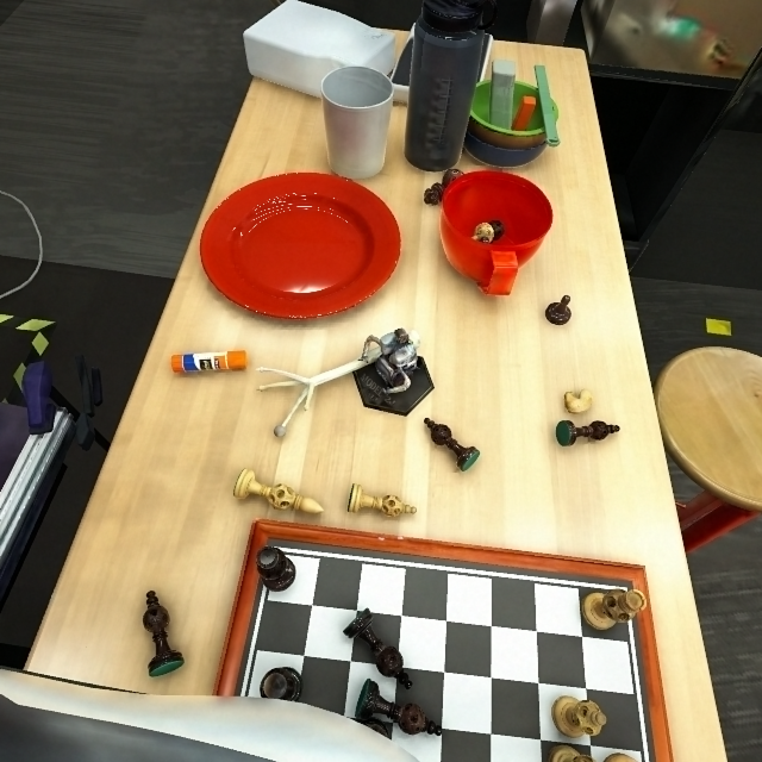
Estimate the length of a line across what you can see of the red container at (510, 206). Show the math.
Real size ~ 14.6 cm
Edge pixels: (458, 271), (519, 176)
Size in pixels = sqrt((519 - 458)**2 + (271 - 176)**2) = 113 px
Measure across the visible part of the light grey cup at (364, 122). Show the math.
Real size ~ 9.0 cm
Edge pixels: (323, 122), (389, 122)
Size in pixels = 389 - 323 = 66 px
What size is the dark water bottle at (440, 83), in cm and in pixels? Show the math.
Real size ~ 18.6 cm
Edge pixels: (427, 171), (449, 33)
Size in pixels = sqrt((449 - 427)**2 + (171 - 33)**2) = 140 px
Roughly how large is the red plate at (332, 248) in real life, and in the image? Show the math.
Real size ~ 25.7 cm
Edge pixels: (200, 245), (401, 245)
Size in pixels = 401 - 200 = 201 px
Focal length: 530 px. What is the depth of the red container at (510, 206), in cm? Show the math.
Distance = focal length * real size / size in pixels = 530 * 14.6 / 113 = 68.5 cm
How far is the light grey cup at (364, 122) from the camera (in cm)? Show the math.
Distance = focal length * real size / size in pixels = 530 * 9.0 / 66 = 72.3 cm
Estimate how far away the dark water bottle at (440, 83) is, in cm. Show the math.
Distance = focal length * real size / size in pixels = 530 * 18.6 / 140 = 70.4 cm
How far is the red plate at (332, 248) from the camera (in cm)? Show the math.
Distance = focal length * real size / size in pixels = 530 * 25.7 / 201 = 67.8 cm
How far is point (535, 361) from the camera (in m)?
0.637
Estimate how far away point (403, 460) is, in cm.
56.3
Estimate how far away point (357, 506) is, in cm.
51.1
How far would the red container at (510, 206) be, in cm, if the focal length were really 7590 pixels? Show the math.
Distance = focal length * real size / size in pixels = 7590 * 14.6 / 113 = 980.7 cm
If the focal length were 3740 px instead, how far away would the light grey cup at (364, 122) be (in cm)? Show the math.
Distance = focal length * real size / size in pixels = 3740 * 9.0 / 66 = 510.0 cm
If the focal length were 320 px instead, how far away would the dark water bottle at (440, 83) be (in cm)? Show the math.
Distance = focal length * real size / size in pixels = 320 * 18.6 / 140 = 42.5 cm
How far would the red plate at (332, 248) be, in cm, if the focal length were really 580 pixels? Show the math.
Distance = focal length * real size / size in pixels = 580 * 25.7 / 201 = 74.2 cm
